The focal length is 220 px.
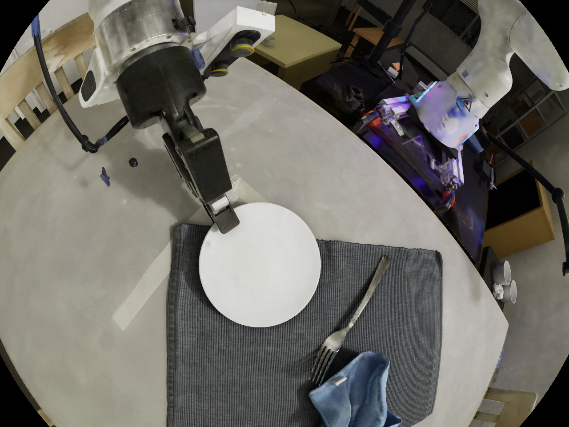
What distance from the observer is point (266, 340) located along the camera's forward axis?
221 mm

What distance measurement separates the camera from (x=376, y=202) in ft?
1.069

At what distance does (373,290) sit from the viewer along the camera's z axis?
0.263 meters

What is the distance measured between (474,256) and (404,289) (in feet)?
0.977

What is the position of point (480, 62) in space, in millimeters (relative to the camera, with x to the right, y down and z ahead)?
(364, -281, 217)

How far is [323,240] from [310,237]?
31 mm

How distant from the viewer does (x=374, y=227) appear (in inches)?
12.13

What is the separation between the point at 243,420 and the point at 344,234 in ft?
0.921

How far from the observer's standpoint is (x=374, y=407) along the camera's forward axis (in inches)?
6.44

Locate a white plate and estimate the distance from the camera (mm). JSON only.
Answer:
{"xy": [284, 271], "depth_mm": 242}

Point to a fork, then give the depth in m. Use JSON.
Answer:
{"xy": [335, 338], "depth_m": 0.235}

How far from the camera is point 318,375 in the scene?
21.4 centimetres

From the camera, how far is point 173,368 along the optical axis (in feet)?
0.600

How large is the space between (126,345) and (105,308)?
0.051 metres

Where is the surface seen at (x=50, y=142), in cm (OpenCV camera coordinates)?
(-43.8, -13.4, 22.4)

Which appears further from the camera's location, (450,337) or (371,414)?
(450,337)

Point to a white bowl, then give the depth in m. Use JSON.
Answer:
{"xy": [502, 270], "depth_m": 0.705}

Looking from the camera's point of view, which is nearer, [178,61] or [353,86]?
[178,61]

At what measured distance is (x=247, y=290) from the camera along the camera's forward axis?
22.4 cm

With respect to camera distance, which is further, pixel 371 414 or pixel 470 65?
pixel 470 65
